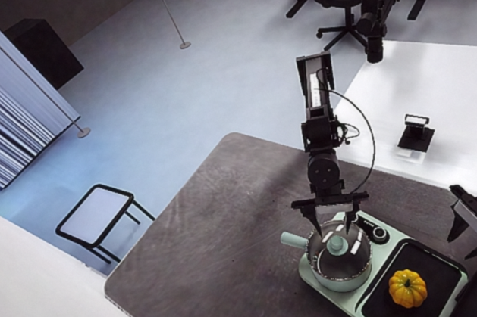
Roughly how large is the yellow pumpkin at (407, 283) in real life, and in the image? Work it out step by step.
Real span ≈ 8.5 cm
Endpoints: (407, 269), (407, 307)
Apparent span = 307 - 269 = 38 px
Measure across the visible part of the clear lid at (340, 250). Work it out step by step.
Real span ≈ 15.7 cm
Endpoints: (305, 250), (371, 250)
Apparent span = 371 - 305 = 66 px
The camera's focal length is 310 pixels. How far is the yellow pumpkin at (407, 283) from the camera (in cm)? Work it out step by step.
Depth = focal length × real span / apparent span = 310 × 8.5 / 38 = 69.3 cm
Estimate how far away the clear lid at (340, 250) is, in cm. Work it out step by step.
Depth = focal length × real span / apparent span = 310 × 15.7 / 66 = 73.7 cm
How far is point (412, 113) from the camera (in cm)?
114.1
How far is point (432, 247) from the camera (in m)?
0.844
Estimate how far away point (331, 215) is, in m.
0.981
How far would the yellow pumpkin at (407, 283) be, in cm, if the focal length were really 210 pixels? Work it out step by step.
Depth = focal length × real span / apparent span = 210 × 8.5 / 38 = 47.0 cm
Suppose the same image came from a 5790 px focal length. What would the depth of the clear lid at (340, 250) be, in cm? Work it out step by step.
Depth = focal length × real span / apparent span = 5790 × 15.7 / 66 = 1377.3 cm
